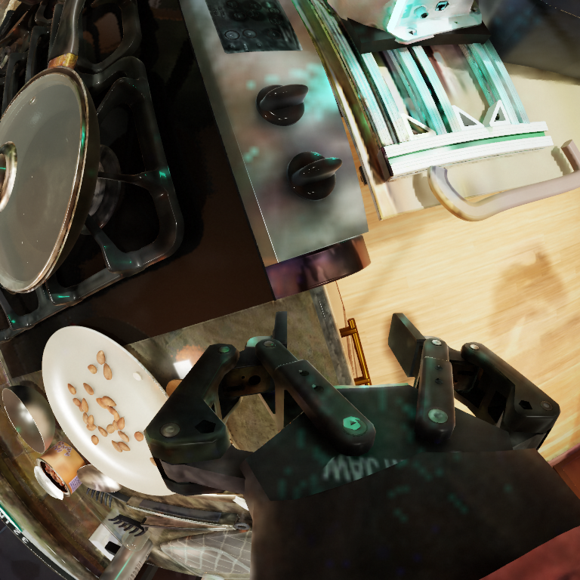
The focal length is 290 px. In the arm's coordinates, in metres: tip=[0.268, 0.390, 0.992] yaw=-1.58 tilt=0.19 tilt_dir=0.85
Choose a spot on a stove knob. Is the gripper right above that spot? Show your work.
Stove knob: pixel (310, 181)
Where the gripper would land: (333, 248)
Error right in the image ~ -0.026 m
Error up in the image ~ 0.097 m
Image right, in the arm's axes = (cos(yaw), sin(yaw)) = (cos(-1.58), sin(-1.58)) = (-0.009, -1.000)
Image up, in the arm's axes = (-sin(yaw), cos(yaw)) = (1.000, -0.009)
Move = error right * image right + error up * image up = -0.026 * (-0.009, -1.000) + 0.097 * (1.000, -0.009) = (0.097, 0.025) m
Goal = tip + move = (0.268, 0.390) + (0.097, 0.025) = (0.365, 0.415) m
Distance to move = sqrt(0.097**2 + 0.025**2) = 0.100 m
Lined up (within 0.02 m)? 0.100 >= 0.02, so no
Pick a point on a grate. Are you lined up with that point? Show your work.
Grate: pixel (128, 87)
Where the gripper would land: (333, 248)
Error right in the image ~ -0.182 m
Error up in the image ~ 0.187 m
Image right, in the arm's axes = (cos(yaw), sin(yaw)) = (cos(-1.58), sin(-1.58)) = (-0.009, -1.000)
Image up, in the arm's axes = (-sin(yaw), cos(yaw)) = (1.000, -0.009)
Move = error right * image right + error up * image up = -0.182 * (-0.009, -1.000) + 0.187 * (1.000, -0.009) = (0.189, 0.180) m
Goal = tip + move = (0.268, 0.390) + (0.189, 0.180) = (0.457, 0.570) m
Distance to move = sqrt(0.189**2 + 0.180**2) = 0.261 m
Lined up (within 0.02 m)? 0.261 >= 0.02, so no
